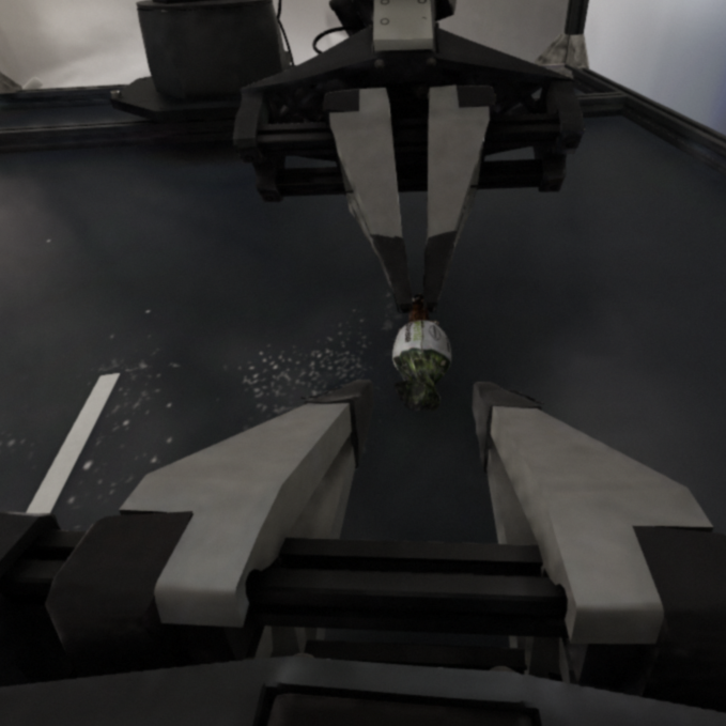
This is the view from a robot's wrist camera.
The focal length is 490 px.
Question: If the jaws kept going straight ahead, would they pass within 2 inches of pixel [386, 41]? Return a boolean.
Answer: False

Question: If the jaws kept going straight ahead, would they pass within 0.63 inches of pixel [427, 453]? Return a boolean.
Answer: False

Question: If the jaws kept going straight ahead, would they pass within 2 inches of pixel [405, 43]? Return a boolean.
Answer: False

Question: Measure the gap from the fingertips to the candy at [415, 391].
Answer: 0.3 inches

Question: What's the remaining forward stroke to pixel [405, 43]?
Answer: 4.0 inches

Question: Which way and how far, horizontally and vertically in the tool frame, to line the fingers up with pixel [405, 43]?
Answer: Left by 0.4 inches and up by 4.2 inches

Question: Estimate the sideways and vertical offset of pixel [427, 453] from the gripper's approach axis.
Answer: Right by 0.1 inches and down by 1.4 inches

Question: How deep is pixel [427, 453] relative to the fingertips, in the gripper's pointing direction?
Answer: 0.6 inches

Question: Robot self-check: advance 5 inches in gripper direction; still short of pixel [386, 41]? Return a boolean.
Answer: False

